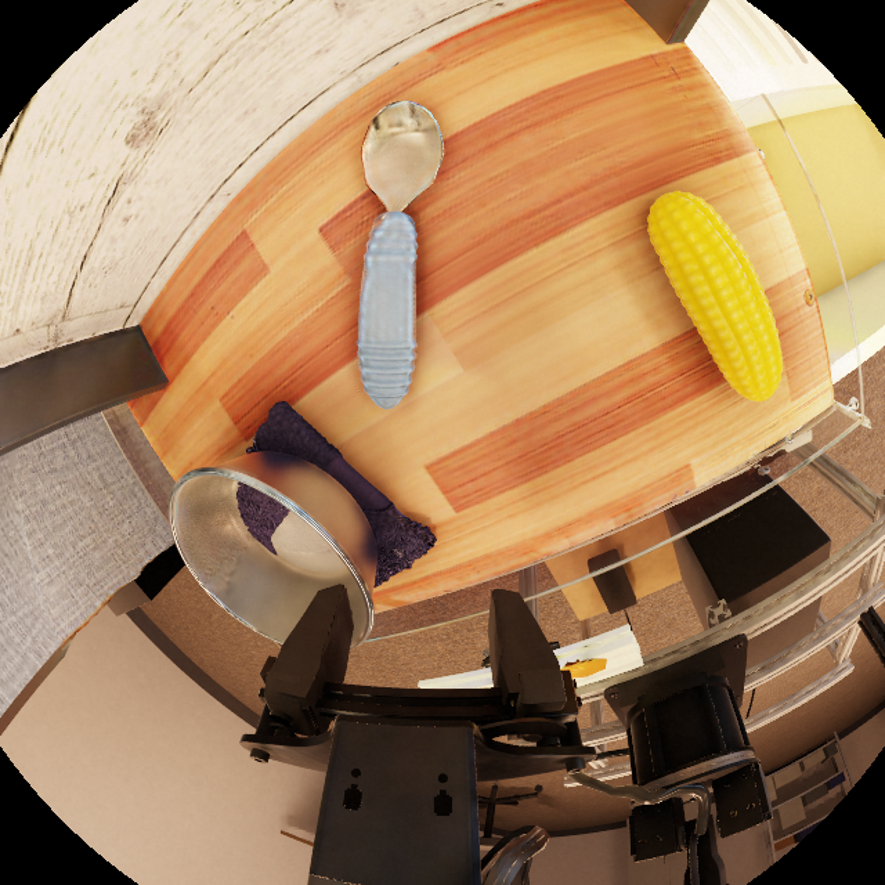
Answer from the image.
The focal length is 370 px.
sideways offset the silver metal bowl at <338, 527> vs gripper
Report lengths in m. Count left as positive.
0.034
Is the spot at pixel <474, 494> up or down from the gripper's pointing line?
up
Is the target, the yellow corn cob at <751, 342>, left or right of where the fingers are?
right
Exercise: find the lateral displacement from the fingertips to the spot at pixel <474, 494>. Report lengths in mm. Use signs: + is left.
-23
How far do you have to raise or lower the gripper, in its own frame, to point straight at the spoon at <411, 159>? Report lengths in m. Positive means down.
-0.169
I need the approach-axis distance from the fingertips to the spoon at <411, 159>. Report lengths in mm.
55
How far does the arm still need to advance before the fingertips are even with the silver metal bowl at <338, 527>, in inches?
0.9
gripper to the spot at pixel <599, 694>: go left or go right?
right
